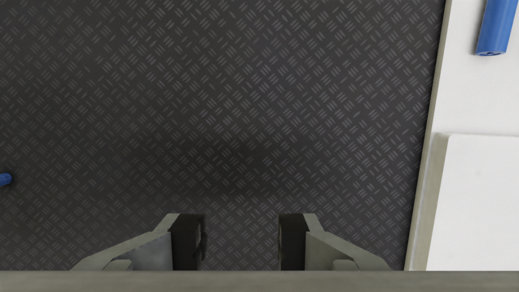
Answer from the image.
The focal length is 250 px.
Which direction along each gripper axis, and how far, to get the fingertips on the thin blue cylinder located at column 502, row 9? Reply in plain English.
To bring the fingertips to the thin blue cylinder located at column 502, row 9, the gripper must move 15.2 cm right, 10.7 cm up and 6.3 cm forward.

Horizontal alignment with the surface at column 111, row 45 requires moving which way, left or right? Reply in plain English.
To reach the surface at column 111, row 45, the hand has to go left.

is the surface at column 61, row 190 on the gripper's right side
Reply YES or NO.
NO

